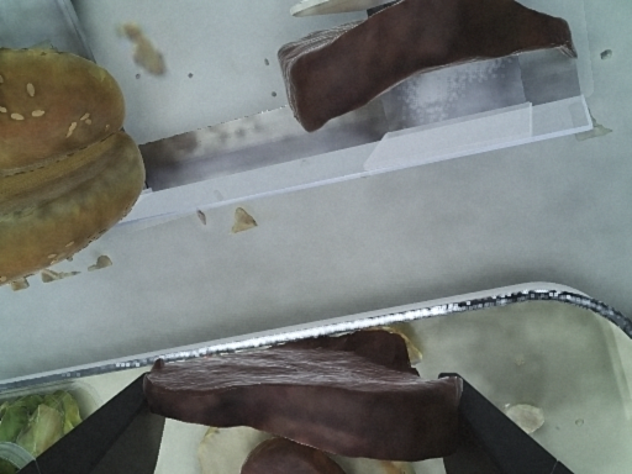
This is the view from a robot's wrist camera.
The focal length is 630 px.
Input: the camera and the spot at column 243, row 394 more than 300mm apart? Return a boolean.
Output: false
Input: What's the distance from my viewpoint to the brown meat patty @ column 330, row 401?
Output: Maybe 11.6cm.
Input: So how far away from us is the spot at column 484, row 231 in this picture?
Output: Maybe 20.0cm.
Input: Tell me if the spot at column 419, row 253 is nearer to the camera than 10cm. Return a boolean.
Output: false
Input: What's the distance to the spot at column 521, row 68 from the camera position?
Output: Depth: 17.4cm.
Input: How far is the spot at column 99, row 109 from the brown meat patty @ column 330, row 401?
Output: The distance is about 10.9cm.
